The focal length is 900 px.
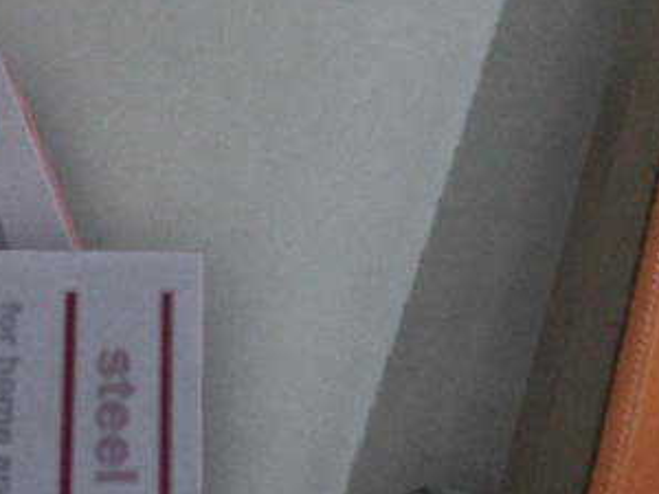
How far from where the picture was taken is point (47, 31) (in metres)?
0.122

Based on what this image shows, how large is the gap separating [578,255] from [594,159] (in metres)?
0.016

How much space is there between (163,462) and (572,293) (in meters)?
0.049

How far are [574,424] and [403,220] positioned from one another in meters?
0.034

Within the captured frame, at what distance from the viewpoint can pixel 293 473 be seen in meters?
0.104

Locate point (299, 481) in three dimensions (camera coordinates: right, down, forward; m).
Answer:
(-0.004, 0.027, 0.103)

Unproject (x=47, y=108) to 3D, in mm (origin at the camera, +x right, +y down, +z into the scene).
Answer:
(-38, -19, 118)

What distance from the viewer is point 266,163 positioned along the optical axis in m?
0.117

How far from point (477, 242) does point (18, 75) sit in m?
0.065

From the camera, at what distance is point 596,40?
5.00 inches

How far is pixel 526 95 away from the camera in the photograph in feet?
0.404

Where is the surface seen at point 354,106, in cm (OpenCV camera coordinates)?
(0.3, -1.9, 12.1)

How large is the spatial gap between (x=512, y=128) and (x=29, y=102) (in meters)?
0.064

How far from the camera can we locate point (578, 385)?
0.095 m

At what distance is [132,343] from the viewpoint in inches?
3.26

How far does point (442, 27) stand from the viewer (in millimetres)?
126

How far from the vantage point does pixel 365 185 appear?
117 millimetres
